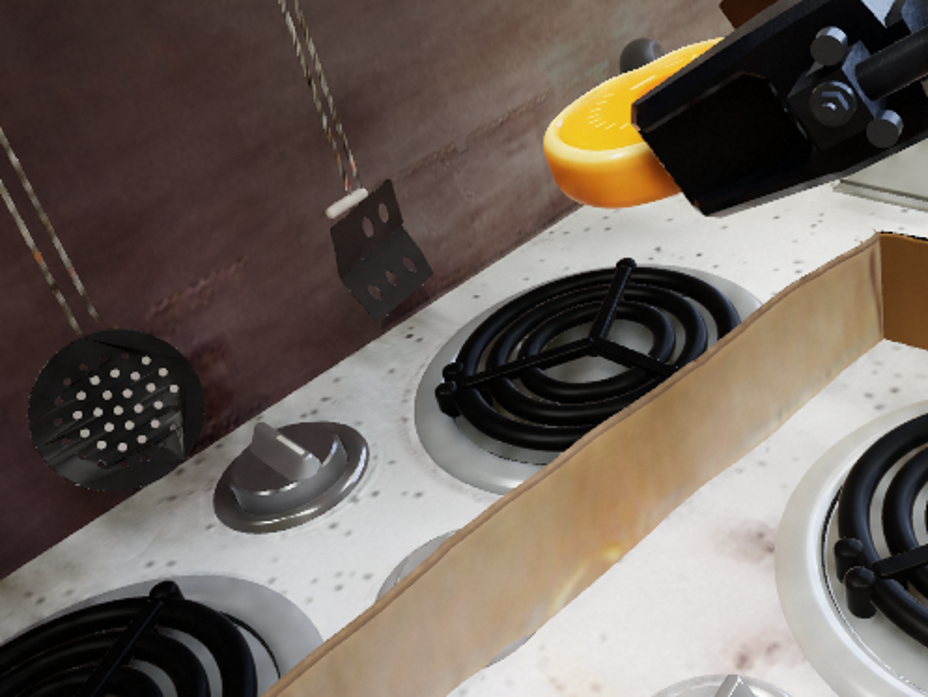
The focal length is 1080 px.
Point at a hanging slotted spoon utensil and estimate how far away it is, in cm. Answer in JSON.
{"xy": [140, 398], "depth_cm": 33.2}
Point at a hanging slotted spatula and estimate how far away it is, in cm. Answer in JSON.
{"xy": [359, 260], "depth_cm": 38.3}
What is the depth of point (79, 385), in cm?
32.3
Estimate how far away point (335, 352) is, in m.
0.439
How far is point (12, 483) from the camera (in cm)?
36.0
